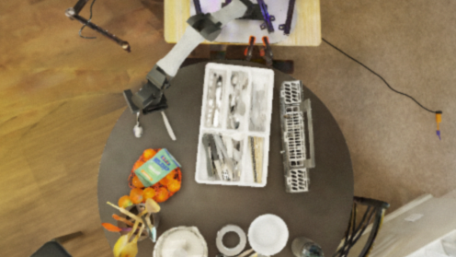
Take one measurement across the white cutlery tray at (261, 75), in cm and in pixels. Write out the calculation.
Actual size ≈ 29.0 cm
Edge pixels: (200, 122), (270, 128)
Size in the image = √((270 - 200)² + (128 - 122)²) = 70 px
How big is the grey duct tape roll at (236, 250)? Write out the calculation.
Actual size ≈ 12.0 cm
Edge pixels: (219, 251), (241, 229)
Size in the image = √((241 - 219)² + (251 - 229)²) = 31 px
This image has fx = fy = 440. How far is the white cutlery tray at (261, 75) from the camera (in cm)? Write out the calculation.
Distance = focal length · actual size / size in the image = 440 · 29.0 / 70 = 182.3 cm
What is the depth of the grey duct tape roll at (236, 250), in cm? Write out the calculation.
Distance = focal length · actual size / size in the image = 440 · 12.0 / 31 = 170.3 cm
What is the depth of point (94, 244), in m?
2.398
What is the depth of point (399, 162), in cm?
276.3
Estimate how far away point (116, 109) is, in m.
2.503
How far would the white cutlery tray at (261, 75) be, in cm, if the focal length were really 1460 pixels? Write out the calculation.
Distance = focal length · actual size / size in the image = 1460 · 29.0 / 70 = 604.9 cm
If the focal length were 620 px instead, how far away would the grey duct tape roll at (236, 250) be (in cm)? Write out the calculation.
Distance = focal length · actual size / size in the image = 620 · 12.0 / 31 = 240.0 cm
